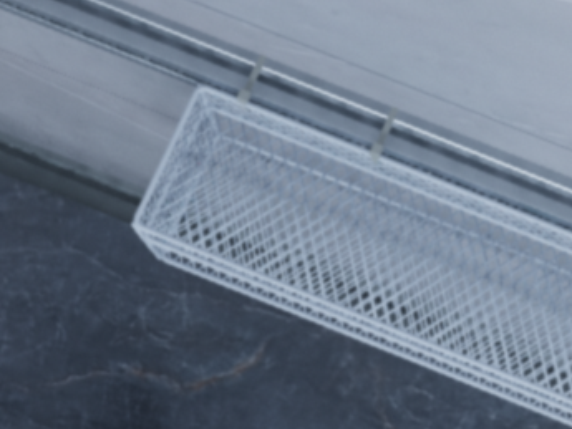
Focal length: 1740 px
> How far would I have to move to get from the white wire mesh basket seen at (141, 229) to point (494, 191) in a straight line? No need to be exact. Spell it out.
Twenty-two centimetres.
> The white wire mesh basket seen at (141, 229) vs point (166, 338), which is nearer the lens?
The white wire mesh basket seen at (141, 229).
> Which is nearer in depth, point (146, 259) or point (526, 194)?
Point (526, 194).
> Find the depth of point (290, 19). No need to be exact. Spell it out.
One hundred three centimetres.
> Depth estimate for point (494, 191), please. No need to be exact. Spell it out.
One hundred eight centimetres.
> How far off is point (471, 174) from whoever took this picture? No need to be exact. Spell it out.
One hundred eight centimetres.
